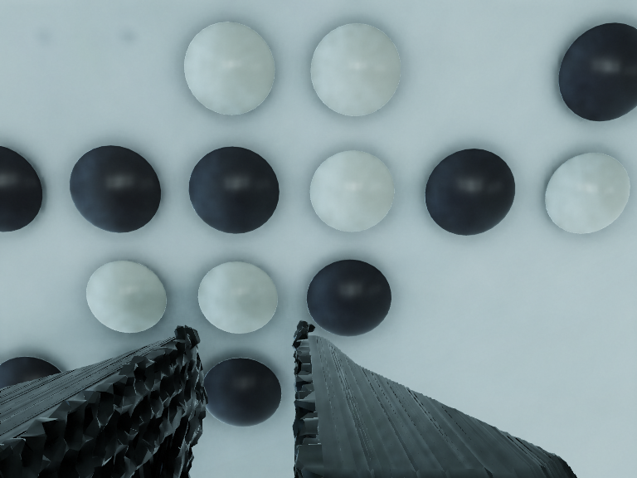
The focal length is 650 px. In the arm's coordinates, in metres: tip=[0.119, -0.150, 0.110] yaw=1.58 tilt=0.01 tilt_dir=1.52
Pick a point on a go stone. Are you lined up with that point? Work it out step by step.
Go stone: pixel (231, 296)
Where the gripper would land: (258, 321)
Gap right in the picture ≈ -0.005 m
Gap up in the picture ≈ 0.007 m
Picture right, in the arm's axes = (cos(yaw), sin(yaw)) = (cos(1.58), sin(1.58)) = (-0.009, 1.000)
Picture up, in the arm's axes = (-sin(yaw), cos(yaw)) = (-1.000, -0.009)
Move = gap right × picture right + gap up × picture up = -0.005 × (-0.009, 1.000) + 0.007 × (-1.000, -0.009) = (-0.007, -0.005) m
Target = tip + move = (0.119, -0.150) + (-0.007, -0.005) = (0.112, -0.155) m
Distance to move = √((-0.007)² + (-0.005)²) = 0.009 m
Lined up (within 0.02 m)? 0.009 < 0.02, so yes
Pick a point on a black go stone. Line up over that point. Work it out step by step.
Black go stone: pixel (230, 392)
Where the gripper would land: (258, 321)
Gap right in the picture ≈ -0.006 m
Gap up in the picture ≈ -0.017 m
Picture right, in the arm's axes = (cos(yaw), sin(yaw)) = (cos(1.58), sin(1.58)) = (-0.009, 1.000)
Picture up, in the arm's axes = (-sin(yaw), cos(yaw)) = (-1.000, -0.009)
Move = gap right × picture right + gap up × picture up = -0.006 × (-0.009, 1.000) + (-0.017) × (-1.000, -0.009) = (0.017, -0.006) m
Target = tip + move = (0.119, -0.150) + (0.017, -0.006) = (0.136, -0.156) m
Distance to move = √(0.017² + (-0.006)²) = 0.018 m
Lined up already (within 0.02 m)? 0.018 < 0.02, so yes
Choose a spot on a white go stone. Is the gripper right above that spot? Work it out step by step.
White go stone: pixel (342, 76)
Where the gripper would land: (258, 321)
Gap right in the picture ≈ 0.017 m
Gap up in the picture ≈ 0.052 m
Picture right, in the arm's axes = (cos(yaw), sin(yaw)) = (cos(1.58), sin(1.58)) = (-0.009, 1.000)
Picture up, in the arm's axes = (-sin(yaw), cos(yaw)) = (-1.000, -0.009)
Move = gap right × picture right + gap up × picture up = 0.017 × (-0.009, 1.000) + 0.052 × (-1.000, -0.009) = (-0.052, 0.017) m
Target = tip + move = (0.119, -0.150) + (-0.052, 0.017) = (0.067, -0.133) m
Distance to move = √((-0.052)² + 0.017²) = 0.055 m
Lined up (within 0.02 m)? 0.055 ≥ 0.02, so no
